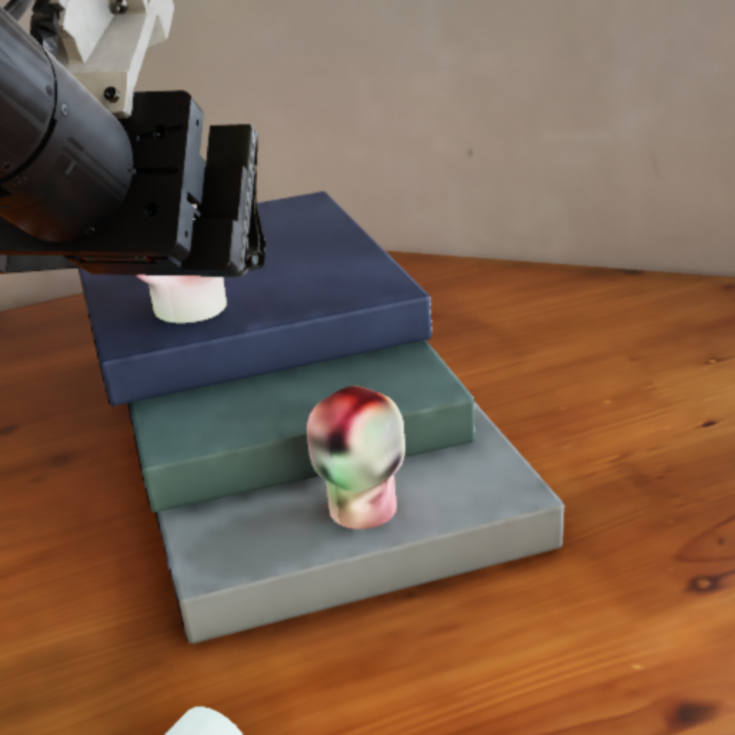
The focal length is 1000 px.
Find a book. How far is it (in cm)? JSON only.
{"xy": [230, 543], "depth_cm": 43.1}
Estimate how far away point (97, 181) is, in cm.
36.7
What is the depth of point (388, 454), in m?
0.414
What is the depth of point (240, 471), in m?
0.454
